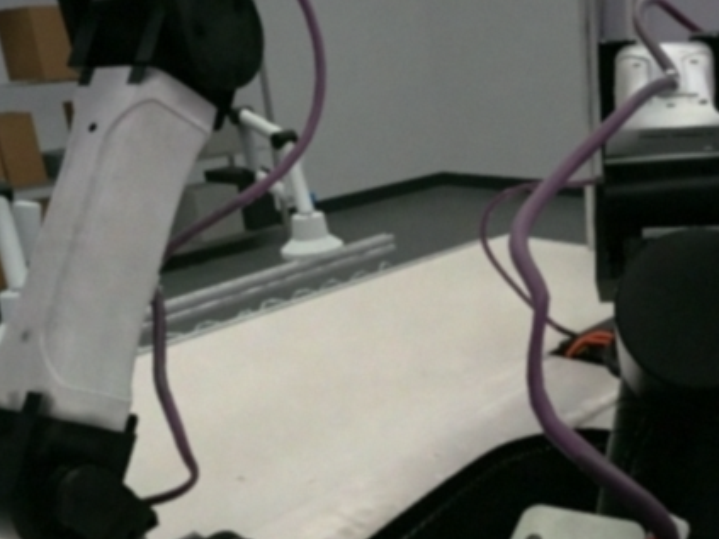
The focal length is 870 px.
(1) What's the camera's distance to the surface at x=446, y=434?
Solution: 76.0 cm
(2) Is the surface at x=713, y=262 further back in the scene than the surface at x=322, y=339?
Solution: no
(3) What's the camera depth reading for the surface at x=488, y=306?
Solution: 109.3 cm
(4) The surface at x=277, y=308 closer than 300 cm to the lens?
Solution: yes
